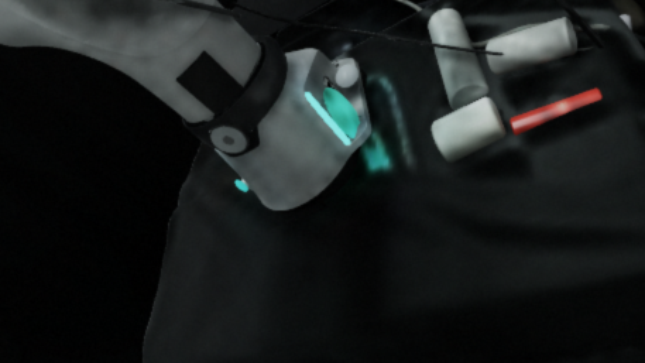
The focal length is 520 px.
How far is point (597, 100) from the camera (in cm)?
40.4
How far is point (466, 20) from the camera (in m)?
0.587
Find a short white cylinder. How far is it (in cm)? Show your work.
Position in the image: (466, 136)
Endpoints: (437, 145), (499, 114)
Span in pixels = √((499 − 437)² + (145 − 114)²) = 69 px
Actual span ≈ 5.9 cm
Depth = focal length × actual span / span in pixels = 520 × 5.9 / 69 = 44.5 cm
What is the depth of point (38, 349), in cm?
108.8
